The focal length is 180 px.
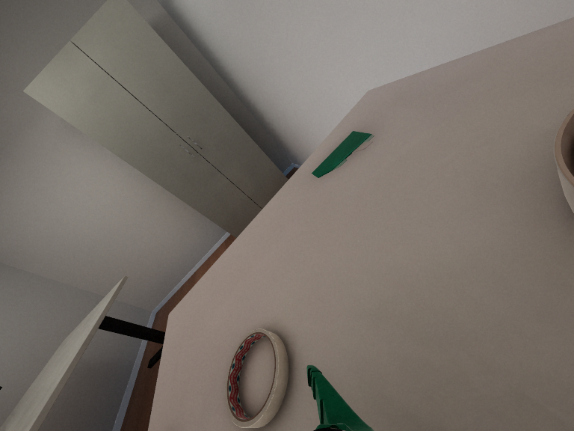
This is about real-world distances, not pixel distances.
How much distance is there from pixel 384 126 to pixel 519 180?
10.38 inches

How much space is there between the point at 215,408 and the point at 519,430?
0.301 meters

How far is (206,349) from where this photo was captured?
328 mm

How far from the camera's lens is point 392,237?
0.231 m

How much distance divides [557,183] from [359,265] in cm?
19.0

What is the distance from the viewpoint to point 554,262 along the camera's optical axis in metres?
0.138

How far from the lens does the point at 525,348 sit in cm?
12.4

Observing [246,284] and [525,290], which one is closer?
[525,290]

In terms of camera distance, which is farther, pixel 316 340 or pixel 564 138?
pixel 316 340

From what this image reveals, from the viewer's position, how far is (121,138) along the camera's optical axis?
143.3cm

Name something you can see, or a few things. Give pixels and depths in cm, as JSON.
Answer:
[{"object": "green flat slab", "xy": [356, 144], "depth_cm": 41.3}, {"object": "masking tape roll", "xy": [232, 400], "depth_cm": 22.2}]

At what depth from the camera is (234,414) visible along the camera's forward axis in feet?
0.671

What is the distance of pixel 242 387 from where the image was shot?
23.9 centimetres

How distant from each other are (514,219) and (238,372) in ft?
1.172

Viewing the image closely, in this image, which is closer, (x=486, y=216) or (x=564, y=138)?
(x=564, y=138)

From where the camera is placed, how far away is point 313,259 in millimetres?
294

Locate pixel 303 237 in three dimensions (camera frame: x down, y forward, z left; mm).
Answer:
(41, 342, -31)

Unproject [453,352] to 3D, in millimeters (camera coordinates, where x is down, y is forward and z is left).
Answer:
(107, 143, -130)
